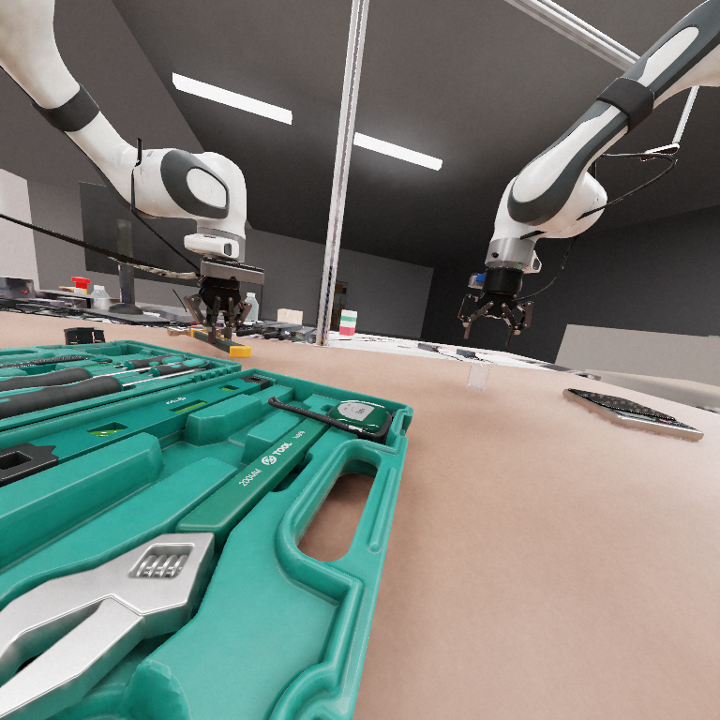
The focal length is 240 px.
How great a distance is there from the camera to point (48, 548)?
3.97 inches

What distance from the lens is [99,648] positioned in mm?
75

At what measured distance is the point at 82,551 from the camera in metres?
0.102

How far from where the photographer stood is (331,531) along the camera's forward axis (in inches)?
6.61

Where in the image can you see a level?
[59, 444]

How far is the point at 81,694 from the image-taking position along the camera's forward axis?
0.071 meters

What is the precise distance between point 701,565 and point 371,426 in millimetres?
272

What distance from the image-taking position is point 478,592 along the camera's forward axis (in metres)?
0.143

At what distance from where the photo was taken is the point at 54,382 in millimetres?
229

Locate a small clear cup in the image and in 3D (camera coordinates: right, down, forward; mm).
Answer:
[473,382], at (278, 54, 591)

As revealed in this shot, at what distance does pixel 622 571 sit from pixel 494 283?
49.4 centimetres

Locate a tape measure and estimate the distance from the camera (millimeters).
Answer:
(377, 431), 239 millimeters

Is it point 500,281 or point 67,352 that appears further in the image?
point 500,281

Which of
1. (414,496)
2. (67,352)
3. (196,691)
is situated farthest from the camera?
(67,352)

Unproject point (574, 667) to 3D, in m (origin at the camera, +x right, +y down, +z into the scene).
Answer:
(0.103, 0.148, 0.117)

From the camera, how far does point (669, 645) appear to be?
0.131m

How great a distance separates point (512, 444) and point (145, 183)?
677mm

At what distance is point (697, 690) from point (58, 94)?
78.1cm

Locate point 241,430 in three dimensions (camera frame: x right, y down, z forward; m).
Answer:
(-0.122, 0.073, 0.250)

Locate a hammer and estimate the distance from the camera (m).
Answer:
[232,349], 0.484 m

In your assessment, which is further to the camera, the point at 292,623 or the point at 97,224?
the point at 97,224

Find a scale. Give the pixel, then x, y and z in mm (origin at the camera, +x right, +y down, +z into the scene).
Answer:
[629,415], at (551, 114, 495)
